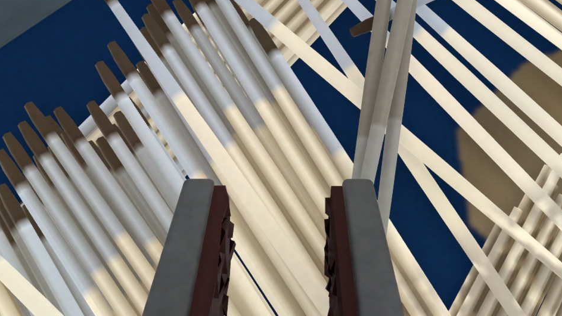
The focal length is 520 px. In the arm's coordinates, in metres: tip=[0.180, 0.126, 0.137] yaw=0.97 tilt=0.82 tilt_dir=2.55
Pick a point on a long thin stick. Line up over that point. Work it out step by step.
Long thin stick: at (561, 79)
Going straight down, the gripper lands at: (284, 225)
Error right in the image ≈ 0.093 m
Error up in the image ≈ 0.049 m
Image right, in the arm's axes = (cos(yaw), sin(yaw)) = (cos(0.97), sin(0.97)) = (0.565, 0.825)
Image up, in the arm's axes = (-sin(yaw), cos(yaw)) = (-0.825, 0.565)
Move = error right × image right + error up × image up = 0.093 × (0.565, 0.825) + 0.049 × (-0.825, 0.565) = (0.012, 0.104) m
Goal = tip + move = (0.180, 0.126) + (0.012, 0.104) = (0.192, 0.230) m
Length of the move = √(0.012² + 0.104²) = 0.105 m
Lined up before moving (within 0.02 m)? 0.105 ≥ 0.02, so no
